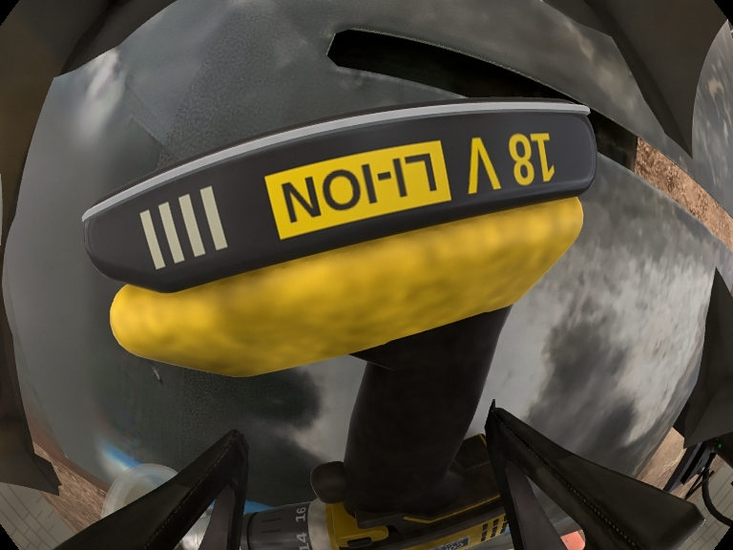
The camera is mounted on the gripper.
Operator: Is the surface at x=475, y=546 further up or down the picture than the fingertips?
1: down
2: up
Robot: 1: down
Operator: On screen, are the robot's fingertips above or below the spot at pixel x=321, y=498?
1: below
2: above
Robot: 2: above
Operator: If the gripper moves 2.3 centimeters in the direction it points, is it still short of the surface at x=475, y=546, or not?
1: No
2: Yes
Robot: 1: No
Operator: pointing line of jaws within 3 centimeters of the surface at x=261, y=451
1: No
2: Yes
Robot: 1: No
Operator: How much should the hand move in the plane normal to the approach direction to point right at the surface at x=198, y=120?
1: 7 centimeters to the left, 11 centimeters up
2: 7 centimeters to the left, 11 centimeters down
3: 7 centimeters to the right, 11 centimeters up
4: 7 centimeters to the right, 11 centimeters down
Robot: 1: 7 centimeters to the left, 11 centimeters up
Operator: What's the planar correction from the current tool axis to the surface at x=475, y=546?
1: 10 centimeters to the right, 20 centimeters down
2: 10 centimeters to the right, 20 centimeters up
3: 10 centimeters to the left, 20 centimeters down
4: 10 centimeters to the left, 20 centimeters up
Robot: 1: 10 centimeters to the right, 20 centimeters down
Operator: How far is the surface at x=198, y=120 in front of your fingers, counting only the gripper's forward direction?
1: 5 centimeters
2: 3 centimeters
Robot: 1: 5 centimeters
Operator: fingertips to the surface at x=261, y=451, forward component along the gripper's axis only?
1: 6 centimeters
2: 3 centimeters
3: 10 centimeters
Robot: 2: 3 centimeters
